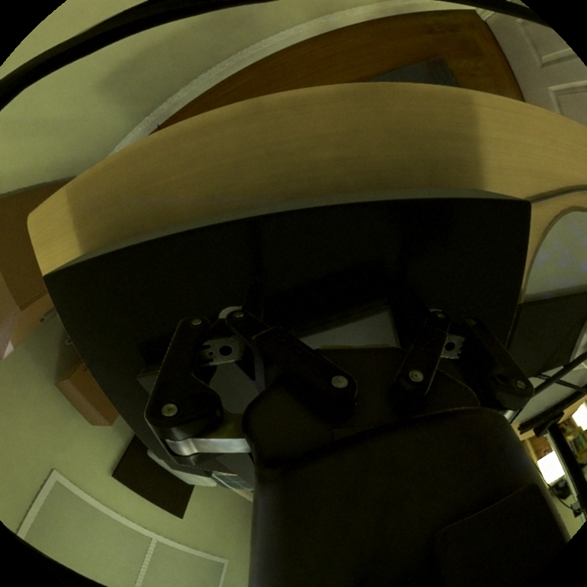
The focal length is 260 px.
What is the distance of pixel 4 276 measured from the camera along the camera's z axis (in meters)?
0.46

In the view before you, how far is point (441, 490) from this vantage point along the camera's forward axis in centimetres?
2.4

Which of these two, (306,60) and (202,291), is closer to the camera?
(202,291)

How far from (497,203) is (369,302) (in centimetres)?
11.4

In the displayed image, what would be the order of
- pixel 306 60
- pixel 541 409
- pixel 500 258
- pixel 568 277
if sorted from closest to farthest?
pixel 500 258 < pixel 568 277 < pixel 541 409 < pixel 306 60

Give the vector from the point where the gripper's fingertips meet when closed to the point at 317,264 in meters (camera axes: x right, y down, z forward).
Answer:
(-0.008, -0.015, -0.011)

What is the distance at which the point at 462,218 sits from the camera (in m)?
0.13

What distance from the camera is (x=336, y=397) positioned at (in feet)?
0.22

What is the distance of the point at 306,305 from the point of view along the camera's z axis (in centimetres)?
17.3

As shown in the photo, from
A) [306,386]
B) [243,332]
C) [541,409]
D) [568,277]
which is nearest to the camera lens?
[306,386]

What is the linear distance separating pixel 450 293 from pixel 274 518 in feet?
0.57

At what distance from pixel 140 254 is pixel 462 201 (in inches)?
8.99

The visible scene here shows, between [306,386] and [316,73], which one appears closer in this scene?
[306,386]

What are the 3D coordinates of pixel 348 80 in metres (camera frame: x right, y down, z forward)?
(0.234, -0.898, 0.798)

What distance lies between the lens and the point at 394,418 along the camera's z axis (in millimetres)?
66

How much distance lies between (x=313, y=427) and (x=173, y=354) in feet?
0.18

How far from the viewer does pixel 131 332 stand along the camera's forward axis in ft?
0.68

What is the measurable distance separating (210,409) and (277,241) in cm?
11.2

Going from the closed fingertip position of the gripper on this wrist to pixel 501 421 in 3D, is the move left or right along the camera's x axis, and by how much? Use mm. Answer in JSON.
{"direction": "right", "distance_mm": 20}

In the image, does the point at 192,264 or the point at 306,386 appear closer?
the point at 306,386

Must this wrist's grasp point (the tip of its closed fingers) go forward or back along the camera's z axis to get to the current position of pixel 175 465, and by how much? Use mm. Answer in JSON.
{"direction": "forward", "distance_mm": 264}

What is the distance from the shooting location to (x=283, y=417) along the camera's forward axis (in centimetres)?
6.7

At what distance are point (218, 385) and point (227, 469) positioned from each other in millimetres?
233

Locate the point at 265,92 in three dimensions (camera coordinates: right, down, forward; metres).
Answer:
(-0.120, -0.868, 0.858)

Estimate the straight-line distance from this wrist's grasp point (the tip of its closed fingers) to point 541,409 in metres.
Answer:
0.59

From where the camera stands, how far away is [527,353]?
253mm

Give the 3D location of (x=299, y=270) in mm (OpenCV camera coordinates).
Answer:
(4, -15, 162)
